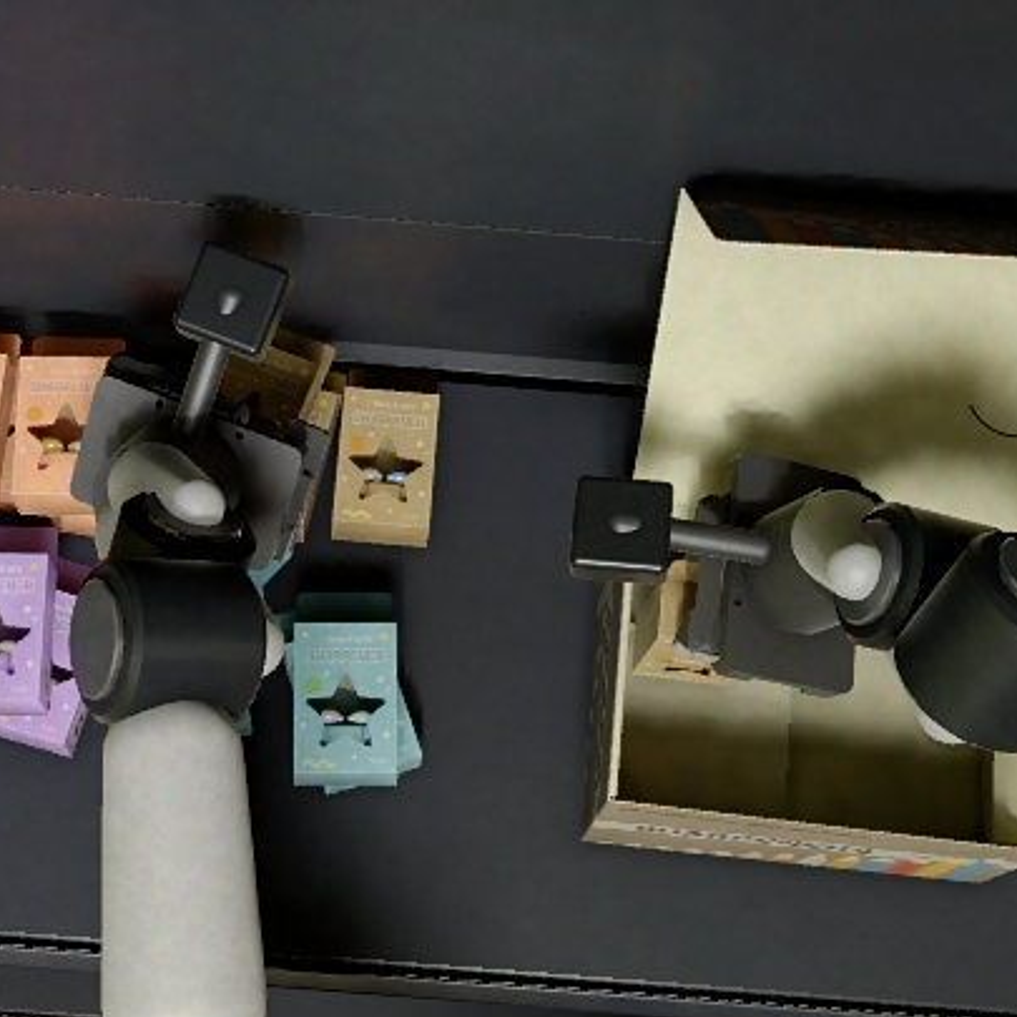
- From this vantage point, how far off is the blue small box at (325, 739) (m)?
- Around 0.918 m.
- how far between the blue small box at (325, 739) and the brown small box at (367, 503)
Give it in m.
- Around 0.136 m.
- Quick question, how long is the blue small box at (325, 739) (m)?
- Around 0.103 m.
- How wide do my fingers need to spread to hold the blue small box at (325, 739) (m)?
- Around 0.050 m.
